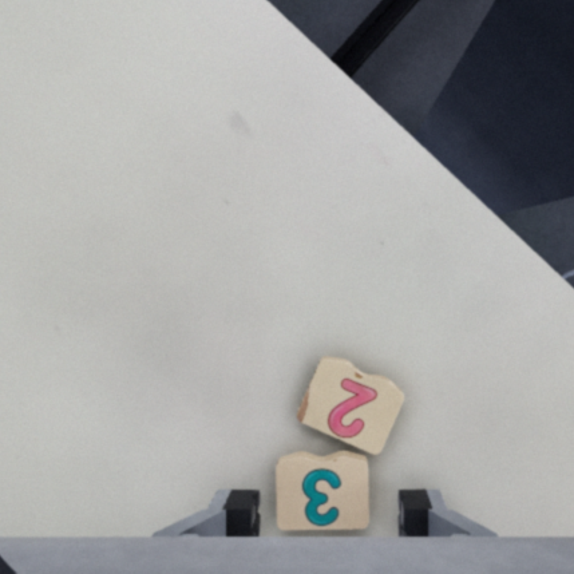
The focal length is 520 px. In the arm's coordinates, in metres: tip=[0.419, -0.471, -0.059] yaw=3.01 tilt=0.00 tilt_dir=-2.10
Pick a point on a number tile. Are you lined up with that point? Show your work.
Number tile: pixel (316, 501)
Spot straight below the gripper: (330, 492)
Error right in the image ≈ -0.006 m
Error up in the image ≈ -0.004 m
Image right, in the arm's axes = (cos(yaw), sin(yaw)) = (cos(3.01), sin(3.01)) = (-0.991, 0.131)
Image up, in the arm's axes = (-sin(yaw), cos(yaw)) = (-0.131, -0.991)
Move = error right · image right + error up · image up = -0.006 · (-0.991, 0.131) + (-0.004) · (-0.131, -0.991) = (0.006, 0.003) m
Target = tip + move = (0.419, -0.471) + (0.006, 0.003) = (0.425, -0.468) m
Distance to move = √(0.006² + 0.003²) = 0.007 m
Lined up (within 0.02 m)? 0.007 < 0.02, so yes
